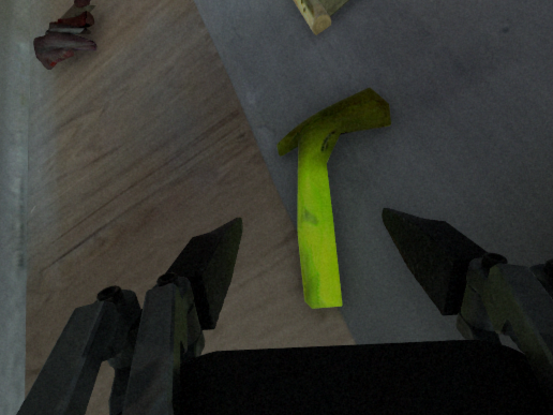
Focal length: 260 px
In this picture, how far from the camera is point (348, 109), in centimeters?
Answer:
17.0 cm
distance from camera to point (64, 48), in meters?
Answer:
0.384 m
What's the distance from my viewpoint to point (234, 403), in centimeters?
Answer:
3.9 cm
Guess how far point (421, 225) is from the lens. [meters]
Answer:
0.092 m
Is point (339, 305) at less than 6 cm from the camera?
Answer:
no
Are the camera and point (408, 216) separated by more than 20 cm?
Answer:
no
